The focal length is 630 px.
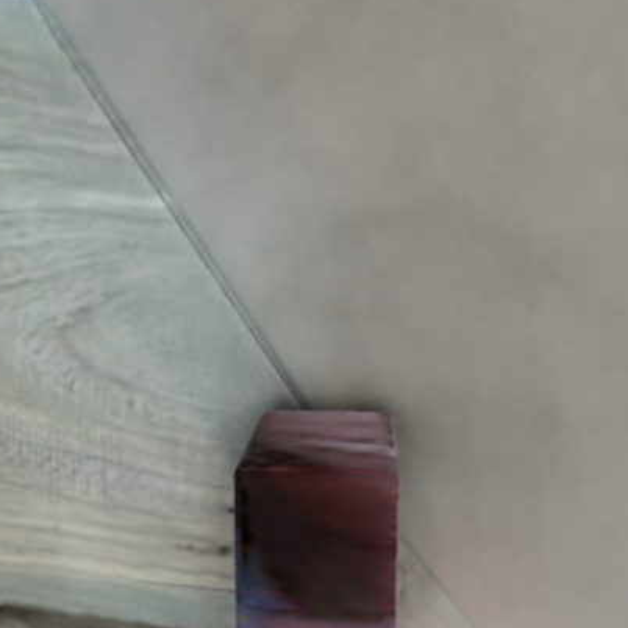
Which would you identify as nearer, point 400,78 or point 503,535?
point 400,78

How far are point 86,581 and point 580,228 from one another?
21.5 centimetres

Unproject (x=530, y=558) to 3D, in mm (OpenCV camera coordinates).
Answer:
(78, 87, 227)

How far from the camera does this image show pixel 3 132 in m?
0.211

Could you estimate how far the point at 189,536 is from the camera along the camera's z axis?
0.765 ft

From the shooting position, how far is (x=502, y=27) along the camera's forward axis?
0.638 ft

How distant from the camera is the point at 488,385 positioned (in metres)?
0.216

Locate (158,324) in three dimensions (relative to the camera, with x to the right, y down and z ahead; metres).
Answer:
(-0.053, 0.003, 0.220)

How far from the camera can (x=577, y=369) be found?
0.213 metres

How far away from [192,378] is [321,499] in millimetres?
72

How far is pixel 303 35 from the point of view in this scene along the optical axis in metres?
0.199

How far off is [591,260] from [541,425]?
60 millimetres

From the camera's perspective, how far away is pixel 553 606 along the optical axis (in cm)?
22.9

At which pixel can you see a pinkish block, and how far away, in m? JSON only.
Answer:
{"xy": [291, 522], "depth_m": 0.175}

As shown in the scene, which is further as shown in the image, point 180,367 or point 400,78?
point 180,367

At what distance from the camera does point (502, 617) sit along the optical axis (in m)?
0.231

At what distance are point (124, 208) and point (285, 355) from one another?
7.3 centimetres
